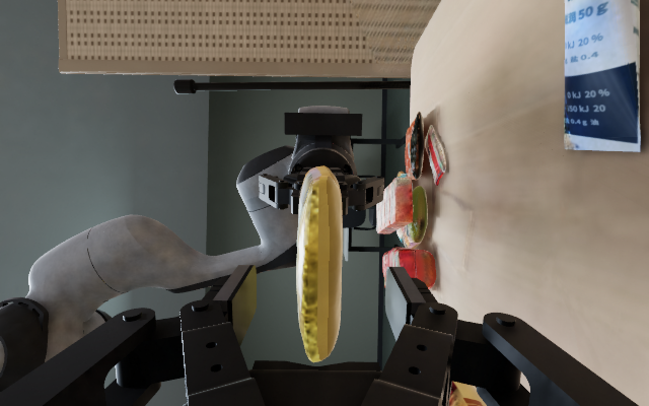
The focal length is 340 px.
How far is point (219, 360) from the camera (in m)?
0.075
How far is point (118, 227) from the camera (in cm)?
48.5
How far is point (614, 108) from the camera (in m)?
0.225
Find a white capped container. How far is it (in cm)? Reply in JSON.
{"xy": [587, 51], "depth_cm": 23.1}
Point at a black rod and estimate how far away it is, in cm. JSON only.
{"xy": [179, 85], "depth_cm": 90.4}
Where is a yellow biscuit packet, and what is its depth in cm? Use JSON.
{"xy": [326, 325], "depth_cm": 16.0}
